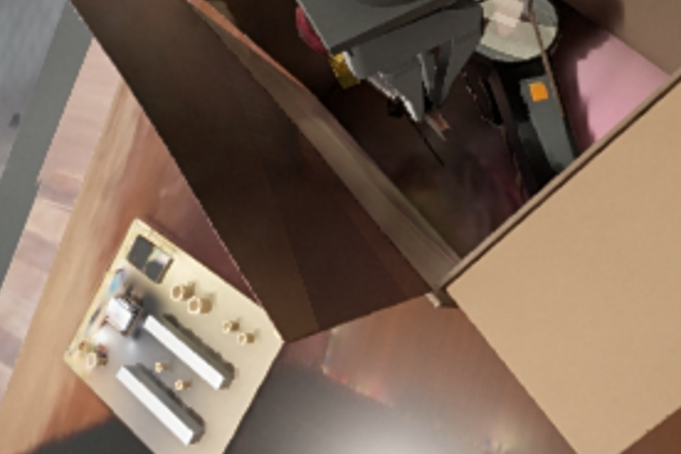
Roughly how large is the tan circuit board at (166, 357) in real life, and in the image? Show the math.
Real size ≈ 16.6 cm
Opposite edges: (123, 419), (221, 281)
Apparent size = √((221 - 123)² + (419 - 281)²) = 169 px
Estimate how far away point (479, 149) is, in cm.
48.1
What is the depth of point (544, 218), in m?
0.268
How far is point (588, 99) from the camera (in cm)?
45.3
